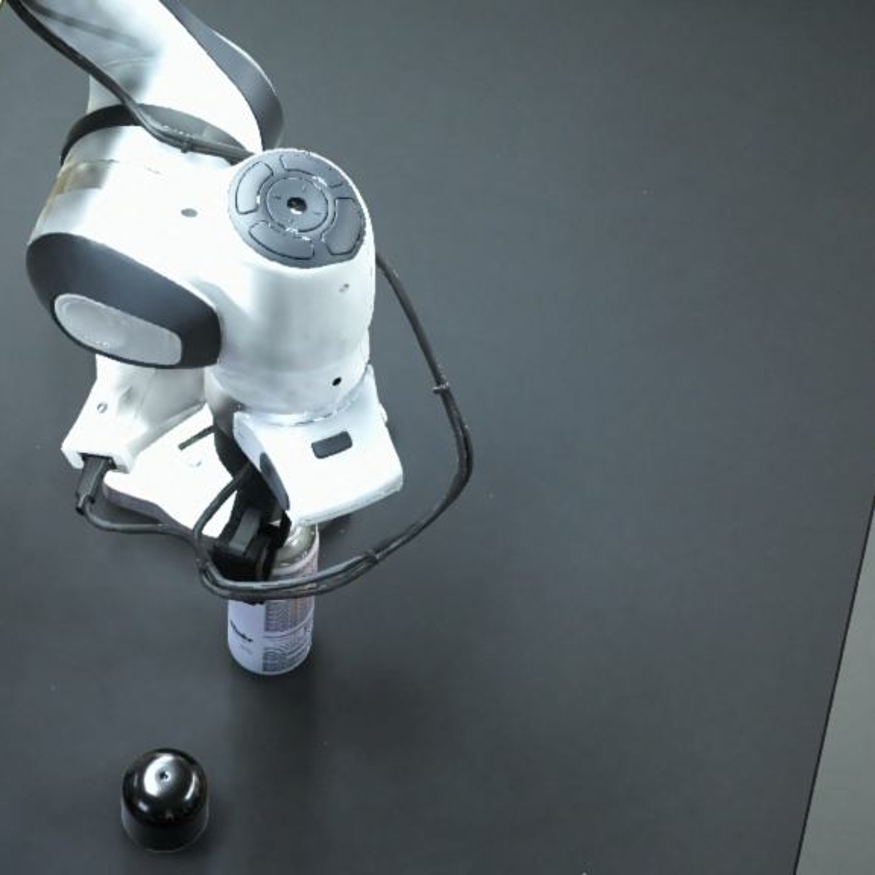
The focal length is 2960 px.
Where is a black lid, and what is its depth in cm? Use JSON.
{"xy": [154, 816], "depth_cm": 175.6}
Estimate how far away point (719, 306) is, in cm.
203.8
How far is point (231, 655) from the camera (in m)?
1.865
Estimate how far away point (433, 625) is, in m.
1.889
